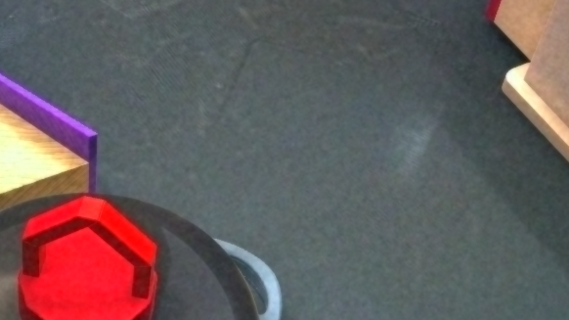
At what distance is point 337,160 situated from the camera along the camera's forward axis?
0.542 m

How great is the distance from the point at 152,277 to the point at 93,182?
0.308ft

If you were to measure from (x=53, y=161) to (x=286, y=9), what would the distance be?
0.197 metres

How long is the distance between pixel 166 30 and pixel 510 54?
0.566 feet

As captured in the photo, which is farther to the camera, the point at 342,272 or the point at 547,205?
the point at 547,205

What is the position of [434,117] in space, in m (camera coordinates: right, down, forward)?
(0.071, -0.020, 0.568)

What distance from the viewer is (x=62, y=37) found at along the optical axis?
0.568 metres

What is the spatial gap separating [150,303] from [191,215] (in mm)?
147

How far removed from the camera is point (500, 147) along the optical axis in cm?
56.1

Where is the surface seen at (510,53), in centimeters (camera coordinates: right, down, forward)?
(11.4, -5.4, 60.6)

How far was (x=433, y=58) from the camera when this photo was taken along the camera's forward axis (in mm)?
596

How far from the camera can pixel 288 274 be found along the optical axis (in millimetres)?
496

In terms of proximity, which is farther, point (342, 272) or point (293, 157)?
point (293, 157)

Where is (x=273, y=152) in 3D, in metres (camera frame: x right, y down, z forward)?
(-0.005, -0.003, 0.539)

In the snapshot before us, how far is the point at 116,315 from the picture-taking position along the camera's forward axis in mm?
359

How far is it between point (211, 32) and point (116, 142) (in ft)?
0.280

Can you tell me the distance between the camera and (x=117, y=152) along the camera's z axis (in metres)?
0.527

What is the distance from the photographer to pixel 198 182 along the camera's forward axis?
522 millimetres

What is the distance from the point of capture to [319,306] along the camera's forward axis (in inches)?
19.18

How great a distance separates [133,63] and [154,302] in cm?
20.0
